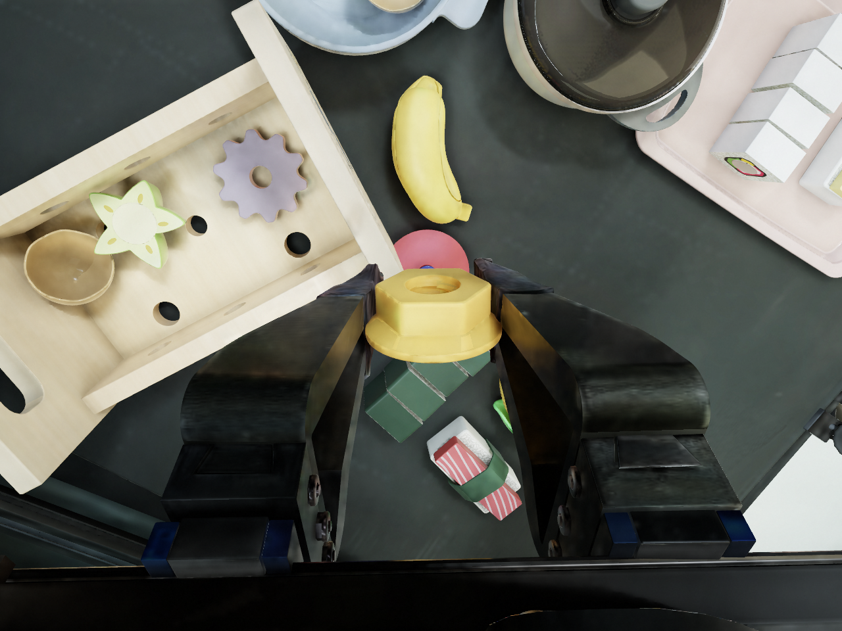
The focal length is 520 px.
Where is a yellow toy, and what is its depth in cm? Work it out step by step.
Location: (454, 321)
Opposite edges: (373, 315), (495, 315)
Span in the image = 495 - 373 = 122 px
Real span ≈ 3.0 cm
Depth = focal length × real span / span in the image = 520 × 3.0 / 122 = 12.8 cm
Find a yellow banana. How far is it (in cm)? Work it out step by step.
Location: (427, 161)
Opposite edges: (408, 87), (442, 223)
Span in the image = √((442 - 408)² + (223 - 87)²) = 140 px
Real span ≈ 8.2 cm
Depth = focal length × real span / span in the image = 520 × 8.2 / 140 = 30.5 cm
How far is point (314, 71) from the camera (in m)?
0.314
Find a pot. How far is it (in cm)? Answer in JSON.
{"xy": [635, 116], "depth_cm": 29.9}
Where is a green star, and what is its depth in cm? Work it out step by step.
Location: (129, 223)
Opposite edges: (127, 250), (144, 180)
Span in the image = √((144 - 127)² + (250 - 180)²) = 72 px
Real span ≈ 4.1 cm
Depth = focal length × real span / span in the image = 520 × 4.1 / 72 = 29.6 cm
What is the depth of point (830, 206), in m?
0.382
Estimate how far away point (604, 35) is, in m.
0.264
